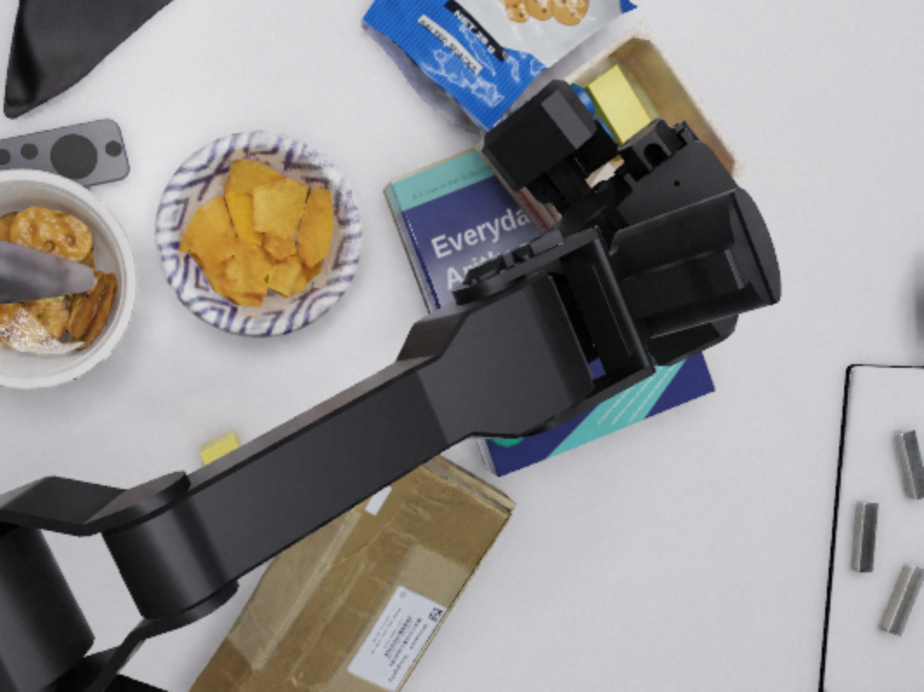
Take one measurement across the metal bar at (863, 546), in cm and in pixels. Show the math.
Real size ~ 6.2 cm
Edge pixels: (861, 572), (867, 499)
Size in pixels = sqrt((867 - 861)**2 + (572 - 499)**2) = 73 px
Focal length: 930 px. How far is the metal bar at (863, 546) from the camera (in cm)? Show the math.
Depth = focal length * real size / size in pixels = 930 * 6.2 / 73 = 79.0 cm
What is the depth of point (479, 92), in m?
0.69
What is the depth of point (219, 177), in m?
0.70
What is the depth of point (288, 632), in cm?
67.2
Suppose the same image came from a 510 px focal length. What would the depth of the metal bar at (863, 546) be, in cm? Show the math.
Depth = focal length * real size / size in pixels = 510 * 6.2 / 73 = 43.3 cm
